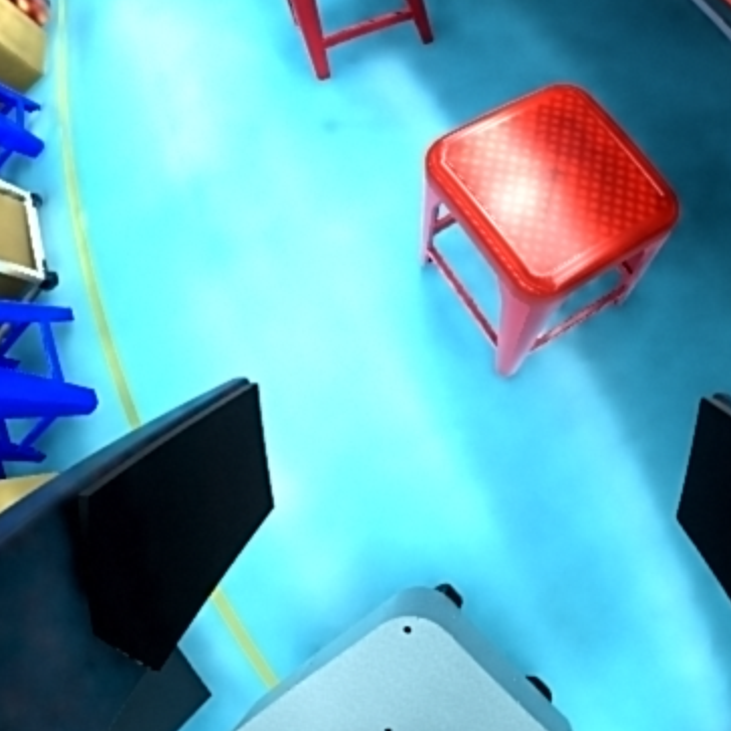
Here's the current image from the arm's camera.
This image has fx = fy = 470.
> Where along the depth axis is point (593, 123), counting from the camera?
About 56.2 centimeters.
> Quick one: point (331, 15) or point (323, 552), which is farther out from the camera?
Point (331, 15).
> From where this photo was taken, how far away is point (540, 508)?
About 91.9 centimeters.
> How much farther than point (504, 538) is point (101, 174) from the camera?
About 41.2 centimeters.
